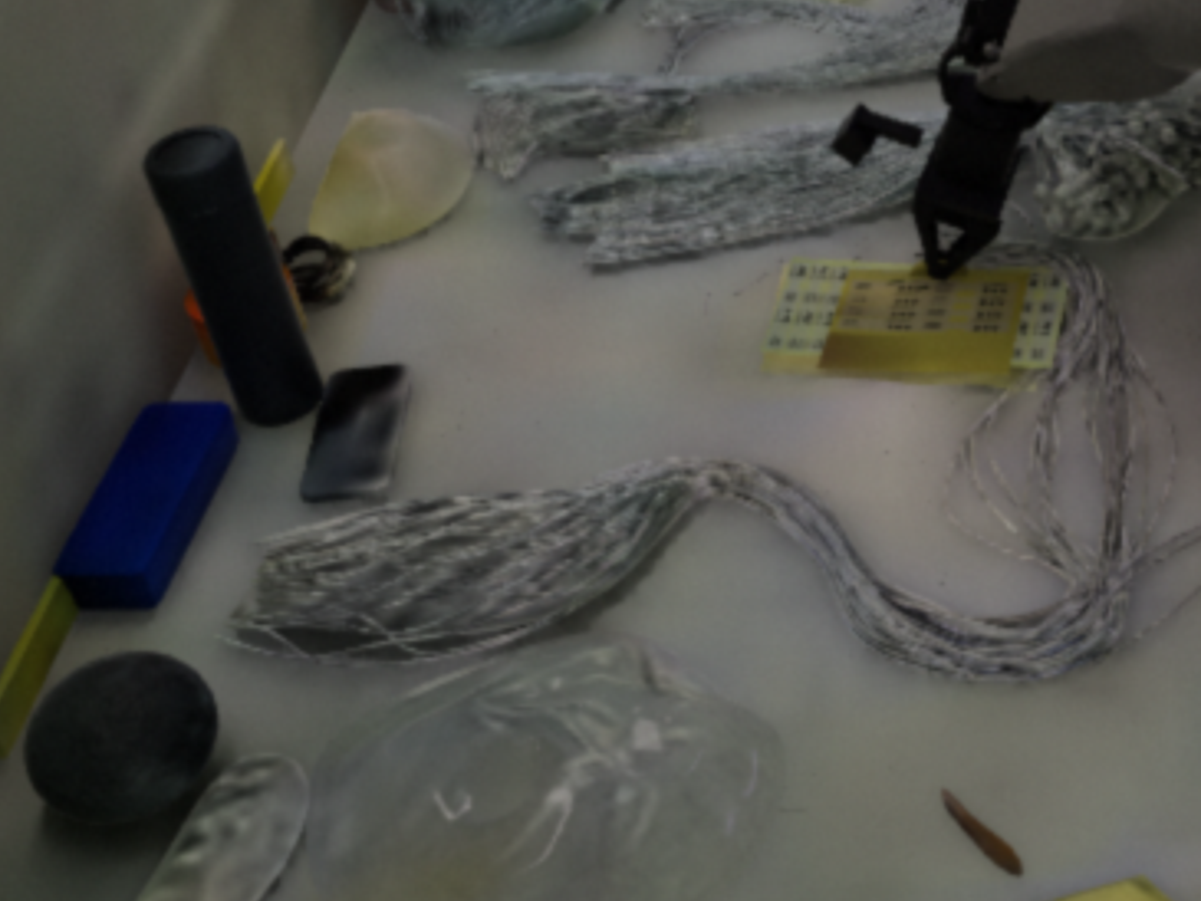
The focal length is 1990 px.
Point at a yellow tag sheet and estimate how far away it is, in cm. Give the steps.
Position in the image: (952, 337)
Opposite edges: (836, 314), (1019, 319)
Size in the image = √((1019 - 836)² + (319 - 314)²) = 183 px
Actual size ≈ 14.2 cm
Distance from the camera = focal length × actual size / size in the image = 1990 × 14.2 / 183 = 154.4 cm
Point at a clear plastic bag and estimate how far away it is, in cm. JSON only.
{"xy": [547, 827], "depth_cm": 113.8}
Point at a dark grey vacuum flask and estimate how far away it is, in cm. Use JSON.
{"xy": [271, 343], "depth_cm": 146.7}
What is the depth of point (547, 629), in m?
1.315
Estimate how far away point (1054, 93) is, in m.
1.375
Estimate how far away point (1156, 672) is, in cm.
122.8
